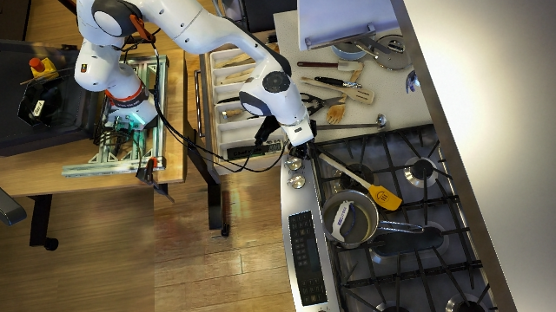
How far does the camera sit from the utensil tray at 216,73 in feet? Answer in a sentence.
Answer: I'd estimate 5.7 feet.
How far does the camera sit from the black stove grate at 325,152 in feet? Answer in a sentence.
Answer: I'd estimate 4.4 feet.
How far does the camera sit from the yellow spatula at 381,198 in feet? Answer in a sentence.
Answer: I'd estimate 4.1 feet.
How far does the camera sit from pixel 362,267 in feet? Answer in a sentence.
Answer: I'd estimate 4.1 feet.
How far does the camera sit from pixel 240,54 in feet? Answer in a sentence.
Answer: I'd estimate 5.8 feet.
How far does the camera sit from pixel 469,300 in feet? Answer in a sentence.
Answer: I'd estimate 3.9 feet.
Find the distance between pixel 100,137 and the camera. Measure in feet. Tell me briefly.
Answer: Around 4.9 feet.
